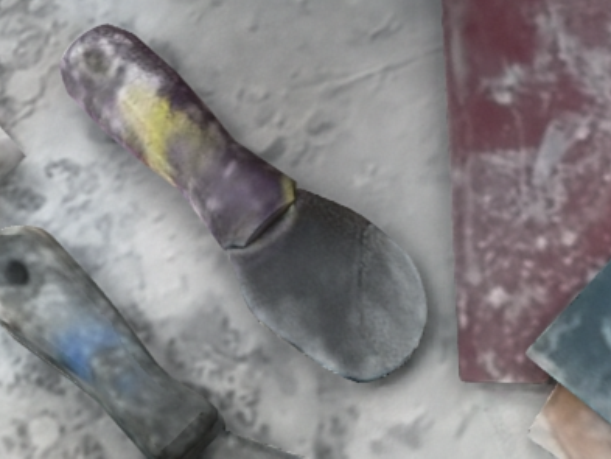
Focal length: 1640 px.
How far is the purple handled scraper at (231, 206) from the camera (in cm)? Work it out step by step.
True size ~ 17.0 cm
Opposite edges: (59, 69), (414, 351)
Size in pixels = sqrt((414 - 59)**2 + (351 - 69)**2) = 453 px
Distance from the camera = focal length * true size / size in pixels = 1640 * 17.0 / 453 = 61.5 cm
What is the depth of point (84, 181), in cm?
61.5
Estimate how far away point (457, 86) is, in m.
0.601
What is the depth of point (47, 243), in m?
0.572
